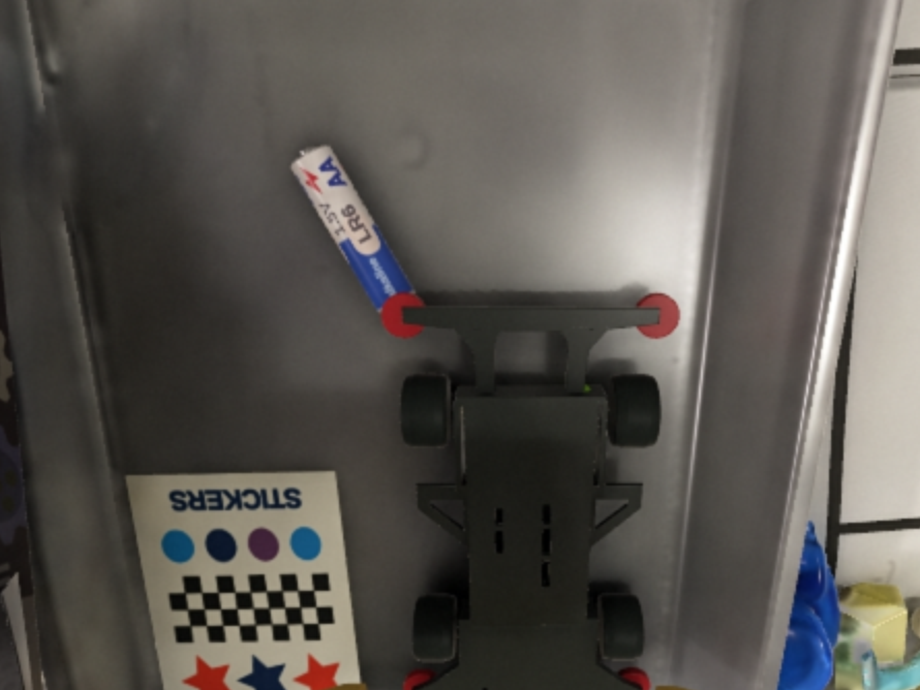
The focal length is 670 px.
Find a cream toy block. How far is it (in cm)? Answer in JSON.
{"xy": [871, 643], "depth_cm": 23.5}
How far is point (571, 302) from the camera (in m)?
0.212
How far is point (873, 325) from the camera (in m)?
0.218
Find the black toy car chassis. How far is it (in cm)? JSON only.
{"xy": [522, 626], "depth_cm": 22.4}
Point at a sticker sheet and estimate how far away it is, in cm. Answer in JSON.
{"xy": [255, 612], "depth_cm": 23.7}
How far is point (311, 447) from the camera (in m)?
0.223
